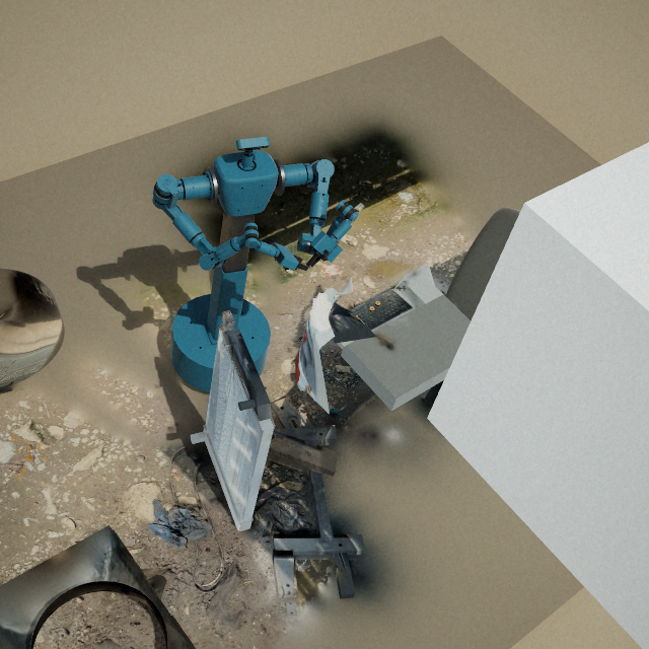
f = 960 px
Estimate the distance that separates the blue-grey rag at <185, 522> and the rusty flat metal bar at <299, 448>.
Approximately 2.4ft
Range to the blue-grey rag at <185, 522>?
Approximately 16.1ft
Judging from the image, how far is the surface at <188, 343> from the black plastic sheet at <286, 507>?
Approximately 3.5ft
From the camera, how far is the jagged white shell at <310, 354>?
Approximately 14.6ft
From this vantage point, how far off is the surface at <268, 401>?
Approximately 14.0ft
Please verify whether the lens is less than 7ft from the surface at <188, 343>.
Nope
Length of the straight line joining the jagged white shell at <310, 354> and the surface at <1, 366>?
Approximately 5.8ft
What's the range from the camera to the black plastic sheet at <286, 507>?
Approximately 16.7ft
